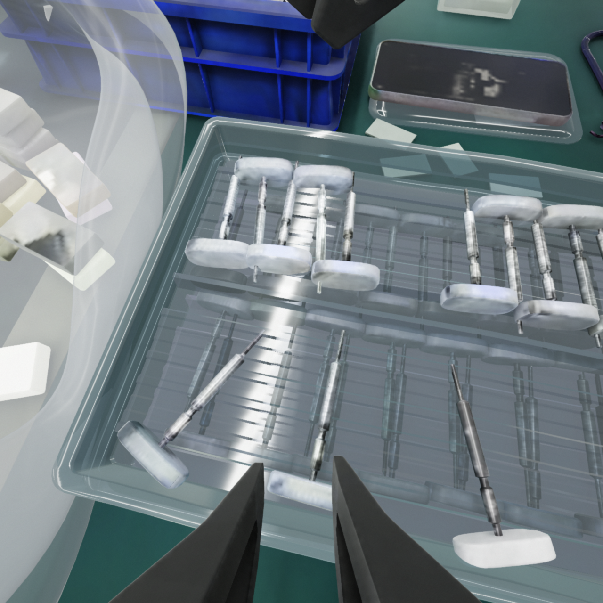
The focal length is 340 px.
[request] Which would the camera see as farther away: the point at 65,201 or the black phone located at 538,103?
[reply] the black phone located at 538,103
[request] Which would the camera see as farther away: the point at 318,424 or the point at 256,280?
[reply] the point at 256,280
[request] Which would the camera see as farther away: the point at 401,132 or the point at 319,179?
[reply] the point at 401,132
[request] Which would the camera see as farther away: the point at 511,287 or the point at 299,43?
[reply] the point at 299,43
